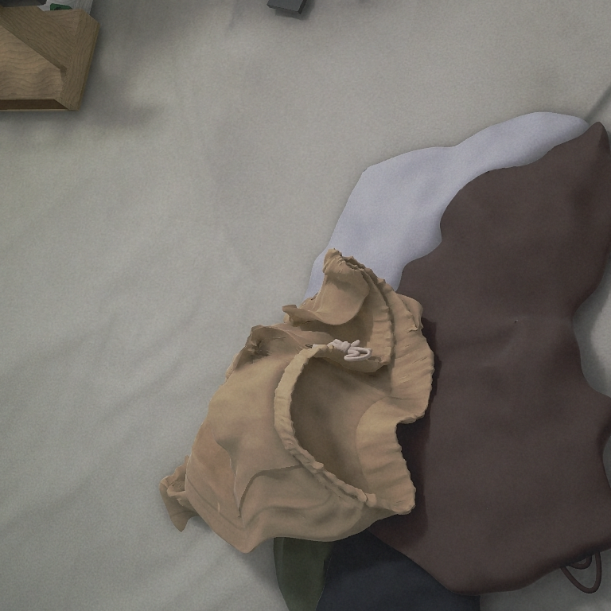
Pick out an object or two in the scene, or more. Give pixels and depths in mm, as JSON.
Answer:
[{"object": "tan shorts", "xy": [299, 384], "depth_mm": 1051}]

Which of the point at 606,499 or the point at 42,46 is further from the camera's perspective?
the point at 42,46

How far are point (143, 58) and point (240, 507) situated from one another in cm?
57.5

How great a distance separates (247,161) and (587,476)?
0.505 metres

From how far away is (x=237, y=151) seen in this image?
51.08 inches

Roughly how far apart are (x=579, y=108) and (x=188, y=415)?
1.585ft

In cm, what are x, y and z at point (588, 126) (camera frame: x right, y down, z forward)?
(26.1, -16.5, 112.5)

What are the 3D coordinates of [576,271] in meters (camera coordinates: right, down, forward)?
(0.236, -0.029, 1.063)

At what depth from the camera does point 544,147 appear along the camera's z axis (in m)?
1.118

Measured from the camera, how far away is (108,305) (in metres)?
1.306

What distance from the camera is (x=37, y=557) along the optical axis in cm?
125.4

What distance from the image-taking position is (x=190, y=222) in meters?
1.296

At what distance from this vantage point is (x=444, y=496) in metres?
1.027

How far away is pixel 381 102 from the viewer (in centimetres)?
123.8

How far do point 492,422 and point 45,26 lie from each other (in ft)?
2.216

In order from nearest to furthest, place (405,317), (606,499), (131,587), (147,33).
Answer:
(606,499) < (405,317) < (131,587) < (147,33)

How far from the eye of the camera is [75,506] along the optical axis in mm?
1249

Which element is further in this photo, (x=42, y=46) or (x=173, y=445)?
(x=42, y=46)
